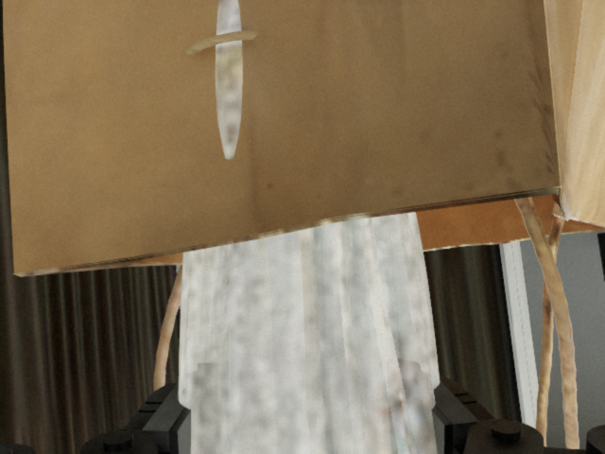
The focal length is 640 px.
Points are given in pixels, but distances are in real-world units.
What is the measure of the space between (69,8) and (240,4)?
0.04m

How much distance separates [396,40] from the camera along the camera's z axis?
96 mm

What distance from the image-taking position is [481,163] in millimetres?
86

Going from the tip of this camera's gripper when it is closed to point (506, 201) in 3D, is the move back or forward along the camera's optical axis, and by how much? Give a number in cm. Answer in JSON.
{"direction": "forward", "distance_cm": 12.4}

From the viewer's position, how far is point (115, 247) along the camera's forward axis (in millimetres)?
126

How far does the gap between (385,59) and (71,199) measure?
72mm

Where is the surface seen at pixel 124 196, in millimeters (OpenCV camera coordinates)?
(-35, -6, 127)

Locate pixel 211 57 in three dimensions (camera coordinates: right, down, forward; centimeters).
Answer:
(-1.7, -3.2, 12.3)

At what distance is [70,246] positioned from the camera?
0.429 ft

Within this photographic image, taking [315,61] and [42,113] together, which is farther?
[42,113]

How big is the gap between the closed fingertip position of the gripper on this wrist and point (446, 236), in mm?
161

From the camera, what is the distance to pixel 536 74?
8.3 cm

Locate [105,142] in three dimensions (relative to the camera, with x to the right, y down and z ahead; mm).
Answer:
(-40, -17, 131)

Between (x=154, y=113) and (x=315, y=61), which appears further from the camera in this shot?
(x=154, y=113)

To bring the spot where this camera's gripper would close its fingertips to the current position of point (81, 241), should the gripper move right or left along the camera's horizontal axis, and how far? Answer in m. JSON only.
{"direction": "left", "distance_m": 0.045}

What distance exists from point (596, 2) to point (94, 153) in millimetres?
103

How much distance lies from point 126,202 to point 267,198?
3.2 cm

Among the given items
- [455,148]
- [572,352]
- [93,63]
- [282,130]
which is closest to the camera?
[455,148]

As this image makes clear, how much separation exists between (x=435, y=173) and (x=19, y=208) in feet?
0.30

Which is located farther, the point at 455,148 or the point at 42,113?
the point at 42,113

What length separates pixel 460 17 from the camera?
90 mm

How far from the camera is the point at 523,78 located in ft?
0.27

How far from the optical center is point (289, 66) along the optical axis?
4.32 inches

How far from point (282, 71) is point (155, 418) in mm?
67

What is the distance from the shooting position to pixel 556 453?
0.11 m

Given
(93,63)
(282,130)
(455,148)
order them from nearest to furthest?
(455,148), (282,130), (93,63)

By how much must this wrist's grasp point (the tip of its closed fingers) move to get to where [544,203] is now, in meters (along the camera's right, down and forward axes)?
(0.100, -0.051, 0.118)
